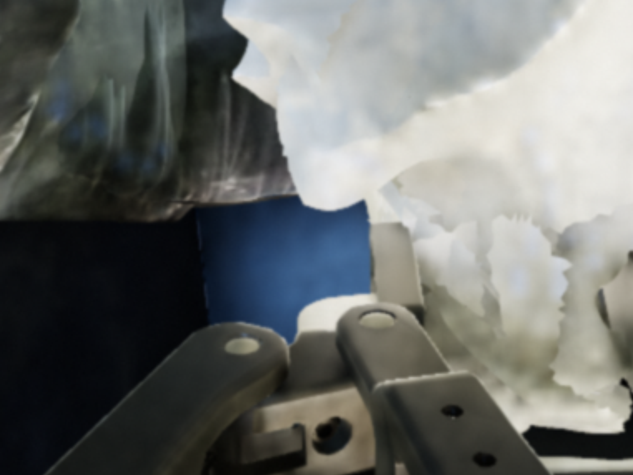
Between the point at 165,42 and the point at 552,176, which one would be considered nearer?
the point at 552,176

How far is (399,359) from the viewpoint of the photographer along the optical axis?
11.4 centimetres

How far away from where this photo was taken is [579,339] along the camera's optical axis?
0.149 metres

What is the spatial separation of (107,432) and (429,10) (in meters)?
0.075

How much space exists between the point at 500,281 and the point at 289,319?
58.7 centimetres

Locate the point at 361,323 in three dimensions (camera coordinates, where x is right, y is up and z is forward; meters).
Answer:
(0.006, -0.012, 0.124)

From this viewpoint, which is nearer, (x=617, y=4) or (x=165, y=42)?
(x=617, y=4)

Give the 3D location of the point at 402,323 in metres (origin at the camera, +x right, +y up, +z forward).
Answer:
(0.012, -0.012, 0.123)

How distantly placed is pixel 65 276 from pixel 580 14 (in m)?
0.423

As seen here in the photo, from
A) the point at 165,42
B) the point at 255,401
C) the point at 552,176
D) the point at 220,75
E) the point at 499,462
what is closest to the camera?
the point at 499,462

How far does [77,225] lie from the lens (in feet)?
1.734

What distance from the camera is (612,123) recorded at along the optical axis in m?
0.142

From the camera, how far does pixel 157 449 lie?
99mm

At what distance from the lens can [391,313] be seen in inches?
4.97

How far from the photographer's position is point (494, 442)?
91mm

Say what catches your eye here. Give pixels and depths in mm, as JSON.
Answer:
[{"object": "white crumpled paper", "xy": [529, 168], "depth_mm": 143}]

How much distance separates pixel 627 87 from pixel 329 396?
6.8 cm

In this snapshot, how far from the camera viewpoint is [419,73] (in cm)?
12.1
